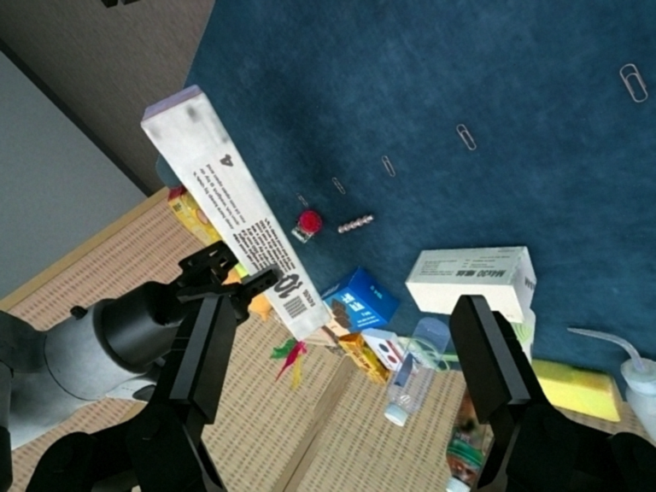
Taken left-right from the claw, the blue cookie box @ (363, 304) is located 2.2 in to the right.
In the gripper's forward direction, the gap from the tips to the clear water bottle @ (433, 338) measures 7.2 in.
With respect to the gripper tips, the lateral displacement of the clear water bottle @ (433, 338) is 6.6 in to the right.
